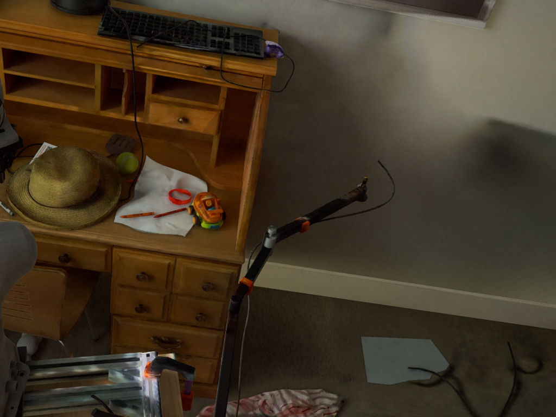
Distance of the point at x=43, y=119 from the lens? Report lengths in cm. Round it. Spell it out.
two hundred three centimetres

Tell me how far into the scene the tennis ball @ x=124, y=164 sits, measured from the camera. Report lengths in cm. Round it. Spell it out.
one hundred eighty-nine centimetres

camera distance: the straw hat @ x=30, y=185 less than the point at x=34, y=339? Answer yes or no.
yes

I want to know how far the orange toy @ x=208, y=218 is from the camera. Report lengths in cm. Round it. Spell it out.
one hundred seventy-nine centimetres

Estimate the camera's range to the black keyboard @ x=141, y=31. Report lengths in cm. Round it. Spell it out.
one hundred seventy-one centimetres

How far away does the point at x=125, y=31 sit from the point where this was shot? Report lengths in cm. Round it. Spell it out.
one hundred sixty-nine centimetres

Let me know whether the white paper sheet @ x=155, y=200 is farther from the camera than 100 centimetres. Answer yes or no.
yes

